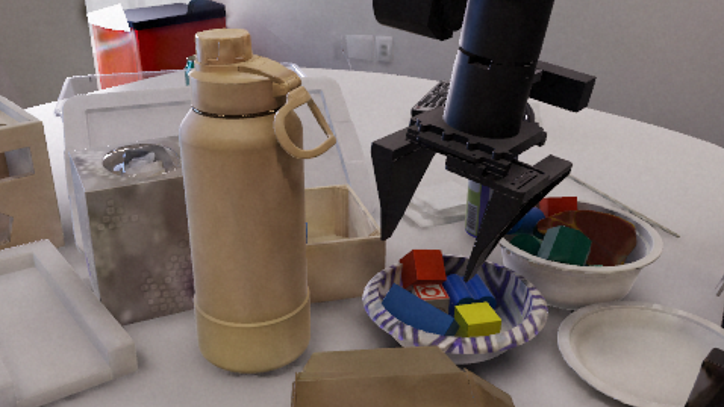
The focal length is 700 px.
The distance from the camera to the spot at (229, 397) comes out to 523 millimeters.
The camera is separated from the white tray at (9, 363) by 531 millimeters.
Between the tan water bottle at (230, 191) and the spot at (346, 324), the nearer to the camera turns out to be the tan water bottle at (230, 191).
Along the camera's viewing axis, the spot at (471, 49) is 484 millimeters out.
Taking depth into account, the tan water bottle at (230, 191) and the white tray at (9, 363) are 233 millimeters apart.
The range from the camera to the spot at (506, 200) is 477 millimeters.
